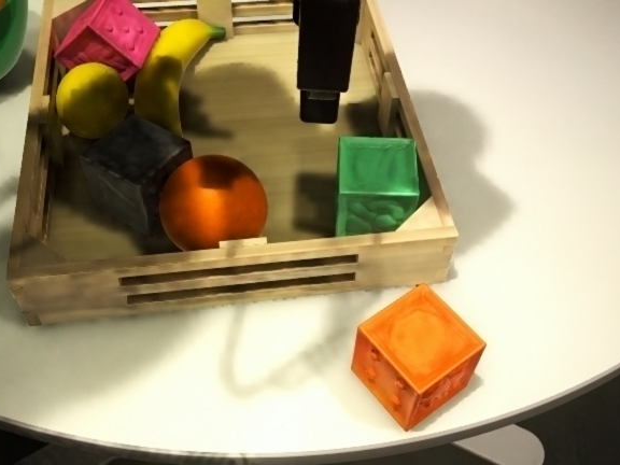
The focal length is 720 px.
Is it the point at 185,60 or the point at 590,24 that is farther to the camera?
the point at 590,24

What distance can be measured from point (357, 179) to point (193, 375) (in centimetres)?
16.9

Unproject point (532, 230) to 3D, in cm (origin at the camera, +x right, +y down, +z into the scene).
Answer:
(16.7, -0.1, 53.9)

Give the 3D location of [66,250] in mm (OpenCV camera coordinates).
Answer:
(-171, 12, 508)

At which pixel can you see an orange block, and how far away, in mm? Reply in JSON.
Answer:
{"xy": [414, 342], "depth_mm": 416}

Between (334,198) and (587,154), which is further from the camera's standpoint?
(587,154)

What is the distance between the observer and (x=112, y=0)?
0.582 metres

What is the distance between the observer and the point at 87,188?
1.786 feet

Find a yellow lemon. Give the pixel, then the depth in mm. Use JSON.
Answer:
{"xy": [94, 110], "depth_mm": 541}

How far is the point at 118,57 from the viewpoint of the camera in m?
0.574

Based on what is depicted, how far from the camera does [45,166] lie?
52.5 centimetres

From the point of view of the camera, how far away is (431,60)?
0.662 m

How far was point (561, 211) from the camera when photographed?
552 millimetres

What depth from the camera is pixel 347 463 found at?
46.13 inches

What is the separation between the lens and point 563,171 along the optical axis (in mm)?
579

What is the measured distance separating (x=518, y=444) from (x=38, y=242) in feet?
3.165

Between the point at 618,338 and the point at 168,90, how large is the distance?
378mm

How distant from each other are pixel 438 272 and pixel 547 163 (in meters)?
0.161

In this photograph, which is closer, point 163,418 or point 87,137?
point 163,418
